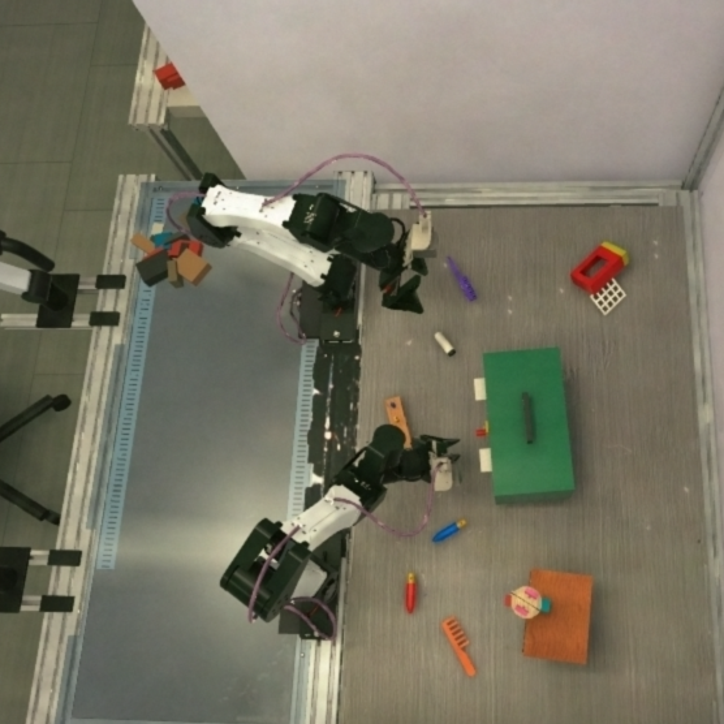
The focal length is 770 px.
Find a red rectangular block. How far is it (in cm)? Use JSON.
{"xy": [612, 255], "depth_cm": 165.0}
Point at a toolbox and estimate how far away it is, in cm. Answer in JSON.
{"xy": [538, 475], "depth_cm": 144.3}
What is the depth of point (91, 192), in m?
2.725
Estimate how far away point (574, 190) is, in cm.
180.7
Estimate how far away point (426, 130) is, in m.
1.640
